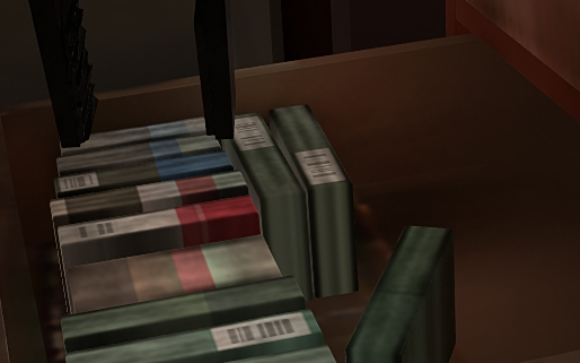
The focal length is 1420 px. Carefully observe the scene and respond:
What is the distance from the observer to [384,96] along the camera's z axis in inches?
28.04

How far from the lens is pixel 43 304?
0.640 m

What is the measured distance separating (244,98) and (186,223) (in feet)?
0.412

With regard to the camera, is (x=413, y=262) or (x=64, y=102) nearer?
(x=64, y=102)

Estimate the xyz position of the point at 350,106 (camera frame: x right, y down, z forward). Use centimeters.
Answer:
(3.0, -3.7, 71.0)

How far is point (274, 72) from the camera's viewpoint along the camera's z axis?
692 mm

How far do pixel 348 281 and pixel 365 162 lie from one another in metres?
0.112

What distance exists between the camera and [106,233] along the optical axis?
1.905ft

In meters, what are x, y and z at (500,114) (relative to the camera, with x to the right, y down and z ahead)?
(0.109, -0.034, 0.733)

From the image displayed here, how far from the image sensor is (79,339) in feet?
1.665

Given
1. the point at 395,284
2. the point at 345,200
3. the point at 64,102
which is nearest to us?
the point at 64,102

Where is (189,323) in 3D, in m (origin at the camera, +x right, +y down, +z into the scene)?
(-0.037, 0.051, 0.515)

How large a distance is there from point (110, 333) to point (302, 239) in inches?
5.01

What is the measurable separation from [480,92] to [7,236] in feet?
0.910

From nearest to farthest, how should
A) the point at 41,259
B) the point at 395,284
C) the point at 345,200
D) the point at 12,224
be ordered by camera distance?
1. the point at 395,284
2. the point at 12,224
3. the point at 345,200
4. the point at 41,259

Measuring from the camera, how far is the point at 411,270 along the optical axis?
0.535 m

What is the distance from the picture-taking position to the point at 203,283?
0.542 meters

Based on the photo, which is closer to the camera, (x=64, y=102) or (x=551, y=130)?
(x=64, y=102)

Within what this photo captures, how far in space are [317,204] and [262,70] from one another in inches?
4.38

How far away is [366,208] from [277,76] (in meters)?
0.079

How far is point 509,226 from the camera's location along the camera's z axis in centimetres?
67.6

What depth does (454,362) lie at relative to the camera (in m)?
0.574

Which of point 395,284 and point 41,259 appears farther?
point 41,259
